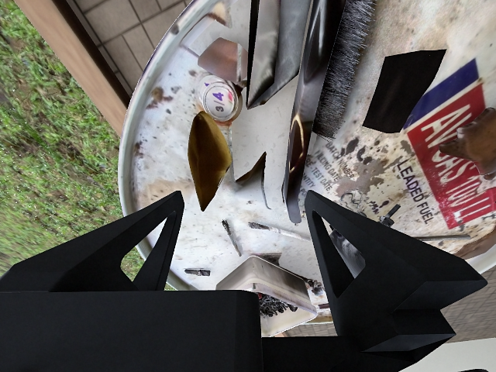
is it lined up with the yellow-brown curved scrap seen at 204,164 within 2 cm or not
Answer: No.
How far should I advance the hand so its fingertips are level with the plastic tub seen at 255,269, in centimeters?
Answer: About 3.6 cm.
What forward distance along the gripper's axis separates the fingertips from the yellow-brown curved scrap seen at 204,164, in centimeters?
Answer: About 5.7 cm.
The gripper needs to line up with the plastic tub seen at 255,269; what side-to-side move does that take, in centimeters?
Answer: 1.4 cm to the right.
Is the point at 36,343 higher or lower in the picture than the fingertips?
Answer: Lower.
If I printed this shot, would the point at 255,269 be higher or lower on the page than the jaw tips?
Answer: Lower.
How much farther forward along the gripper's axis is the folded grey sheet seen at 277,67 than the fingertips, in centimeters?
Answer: About 7.7 cm.
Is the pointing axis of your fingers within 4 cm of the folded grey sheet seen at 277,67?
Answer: No.
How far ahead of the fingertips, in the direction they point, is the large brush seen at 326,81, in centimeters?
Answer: About 6.2 cm.
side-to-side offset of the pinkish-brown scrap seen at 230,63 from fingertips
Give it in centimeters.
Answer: 1.1 cm to the left.
